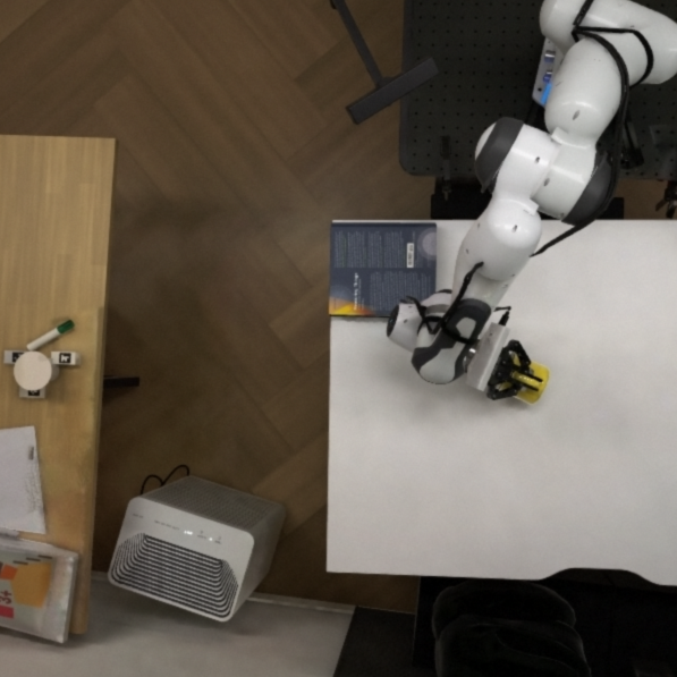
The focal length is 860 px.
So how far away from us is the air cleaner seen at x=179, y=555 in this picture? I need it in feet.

7.2 feet

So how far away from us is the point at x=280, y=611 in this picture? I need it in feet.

8.3 feet

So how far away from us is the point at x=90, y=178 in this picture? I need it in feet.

6.9 feet

